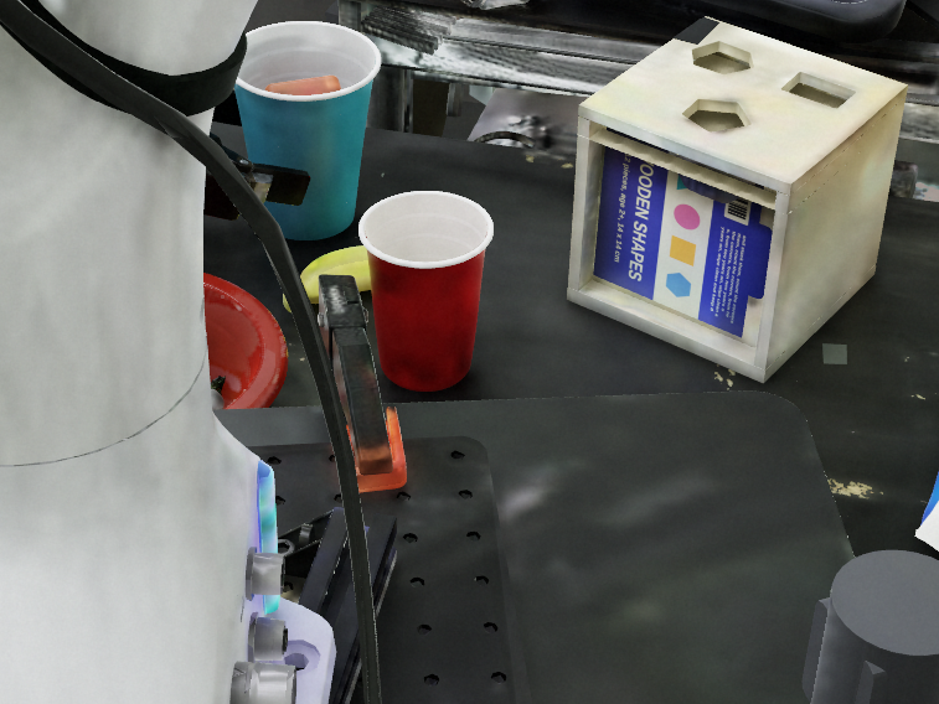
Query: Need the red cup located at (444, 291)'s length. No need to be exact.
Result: 0.1 m
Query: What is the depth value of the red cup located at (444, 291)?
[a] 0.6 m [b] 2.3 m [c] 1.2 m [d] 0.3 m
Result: c
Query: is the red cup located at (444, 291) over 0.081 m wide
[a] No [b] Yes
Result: a
